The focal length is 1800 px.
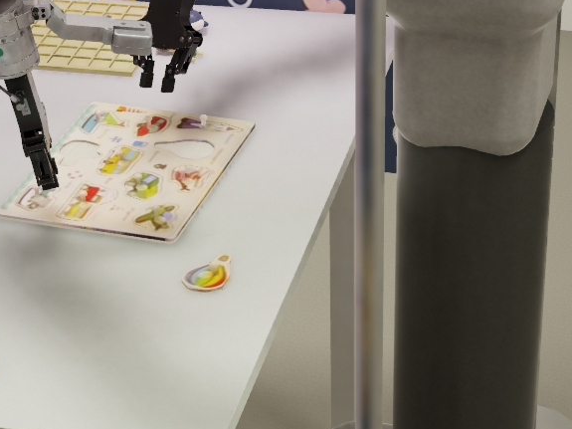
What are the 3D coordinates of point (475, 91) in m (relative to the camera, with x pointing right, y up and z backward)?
(0.194, 0.127, -1.844)

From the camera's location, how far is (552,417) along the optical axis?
2.901 metres

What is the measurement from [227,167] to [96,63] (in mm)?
341

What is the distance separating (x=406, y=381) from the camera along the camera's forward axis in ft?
6.845

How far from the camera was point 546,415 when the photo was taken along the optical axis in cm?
290.6

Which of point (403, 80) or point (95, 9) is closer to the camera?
point (403, 80)

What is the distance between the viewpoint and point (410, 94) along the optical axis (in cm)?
187.0

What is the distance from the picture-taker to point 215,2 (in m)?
2.544

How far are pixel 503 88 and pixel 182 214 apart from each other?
410 mm

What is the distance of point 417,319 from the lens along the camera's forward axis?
202.6cm

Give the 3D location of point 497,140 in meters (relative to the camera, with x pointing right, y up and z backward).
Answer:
(0.220, 0.076, -1.865)

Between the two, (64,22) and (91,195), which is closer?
(64,22)

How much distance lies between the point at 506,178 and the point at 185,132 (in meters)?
0.463

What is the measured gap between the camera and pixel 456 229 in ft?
6.361

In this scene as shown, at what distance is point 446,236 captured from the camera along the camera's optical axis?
1948mm

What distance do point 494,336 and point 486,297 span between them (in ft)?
0.183

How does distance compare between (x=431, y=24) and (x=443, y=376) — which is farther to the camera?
(x=443, y=376)
